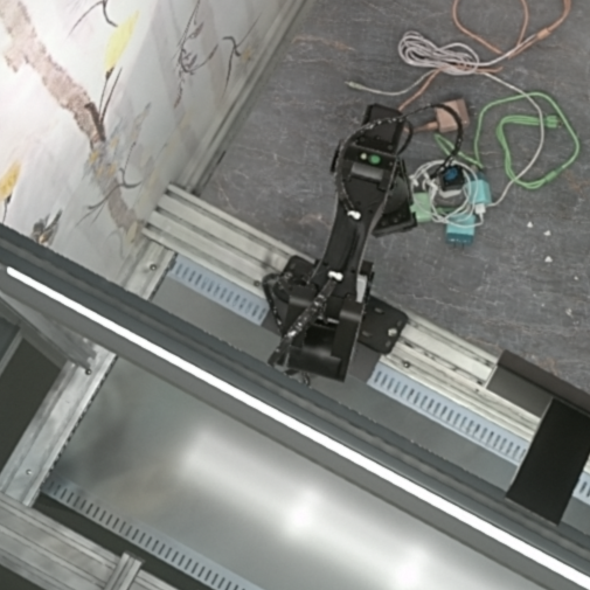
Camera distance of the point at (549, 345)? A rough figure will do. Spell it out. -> Seven feet.
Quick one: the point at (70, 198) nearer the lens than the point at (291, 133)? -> Yes.
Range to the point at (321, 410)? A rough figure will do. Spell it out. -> Four feet.
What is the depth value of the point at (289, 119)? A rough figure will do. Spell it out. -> Eight feet.
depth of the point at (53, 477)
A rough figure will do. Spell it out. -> Seven feet.
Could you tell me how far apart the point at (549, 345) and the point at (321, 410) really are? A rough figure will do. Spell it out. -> Three feet.
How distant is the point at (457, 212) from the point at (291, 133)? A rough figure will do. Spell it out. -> One foot.
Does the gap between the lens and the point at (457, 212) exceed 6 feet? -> Yes.
